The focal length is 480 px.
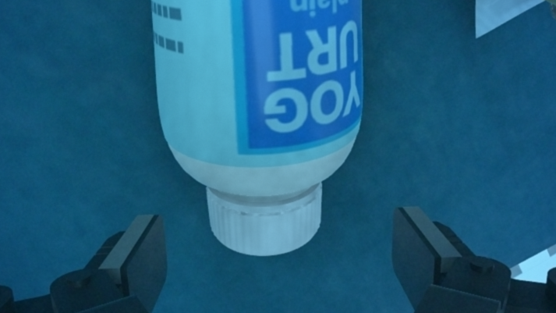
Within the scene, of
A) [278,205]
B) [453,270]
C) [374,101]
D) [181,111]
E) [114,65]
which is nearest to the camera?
[453,270]

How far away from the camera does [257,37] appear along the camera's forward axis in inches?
4.62

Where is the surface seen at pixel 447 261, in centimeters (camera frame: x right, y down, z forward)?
(4.0, 2.5, 11.2)

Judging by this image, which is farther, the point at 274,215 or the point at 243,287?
the point at 243,287

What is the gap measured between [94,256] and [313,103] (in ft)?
0.233

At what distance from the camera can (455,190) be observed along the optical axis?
223 mm

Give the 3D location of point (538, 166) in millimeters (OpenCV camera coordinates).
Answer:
(123, 5, 224)

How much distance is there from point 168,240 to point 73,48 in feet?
0.290

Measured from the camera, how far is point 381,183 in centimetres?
21.5

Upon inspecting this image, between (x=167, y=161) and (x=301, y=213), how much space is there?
0.068 m

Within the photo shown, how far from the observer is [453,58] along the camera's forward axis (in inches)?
7.77

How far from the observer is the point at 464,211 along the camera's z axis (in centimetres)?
22.8

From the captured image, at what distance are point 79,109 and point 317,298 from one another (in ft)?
0.461

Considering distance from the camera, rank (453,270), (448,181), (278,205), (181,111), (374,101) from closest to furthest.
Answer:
1. (453,270)
2. (181,111)
3. (278,205)
4. (374,101)
5. (448,181)

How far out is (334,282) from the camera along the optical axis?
0.233 meters

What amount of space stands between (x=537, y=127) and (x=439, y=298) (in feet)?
0.538

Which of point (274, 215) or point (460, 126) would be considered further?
point (460, 126)

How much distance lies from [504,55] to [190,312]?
183mm

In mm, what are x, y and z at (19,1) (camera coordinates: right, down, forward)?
(-90, -54, 166)

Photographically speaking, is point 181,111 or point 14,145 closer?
point 181,111

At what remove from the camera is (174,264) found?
0.216 metres

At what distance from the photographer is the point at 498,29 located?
19.5 centimetres

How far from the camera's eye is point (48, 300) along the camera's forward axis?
0.106 meters
